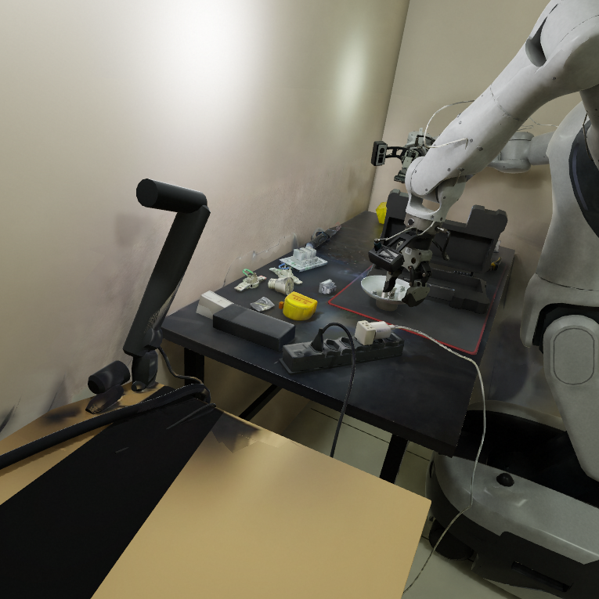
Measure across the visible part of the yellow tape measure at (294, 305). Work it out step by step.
Actual size ~ 7.4 cm
Endpoints: (282, 301), (314, 313)
Size in pixels = sqrt((314 - 282)**2 + (313 - 301)**2) = 34 px
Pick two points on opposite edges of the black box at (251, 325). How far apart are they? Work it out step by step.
Actual size ~ 16.1 cm
Endpoints: (215, 313), (292, 340)
Size in pixels = sqrt((292 - 215)**2 + (340 - 313)**2) = 82 px
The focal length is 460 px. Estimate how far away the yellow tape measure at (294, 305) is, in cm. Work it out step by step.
Distance from the camera = focal length * actual size / size in pixels = 460 * 7.4 / 34 = 100.1 cm
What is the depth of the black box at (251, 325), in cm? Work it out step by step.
Distance from the camera = focal length * actual size / size in pixels = 460 * 16.1 / 82 = 90.3 cm
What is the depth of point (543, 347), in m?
1.204
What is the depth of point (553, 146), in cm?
105.3
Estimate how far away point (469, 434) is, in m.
1.681
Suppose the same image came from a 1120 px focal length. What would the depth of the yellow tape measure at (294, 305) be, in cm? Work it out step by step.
Distance from the camera = focal length * actual size / size in pixels = 1120 * 7.4 / 34 = 243.8 cm
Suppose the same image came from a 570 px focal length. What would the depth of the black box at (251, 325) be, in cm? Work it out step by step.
Distance from the camera = focal length * actual size / size in pixels = 570 * 16.1 / 82 = 111.9 cm
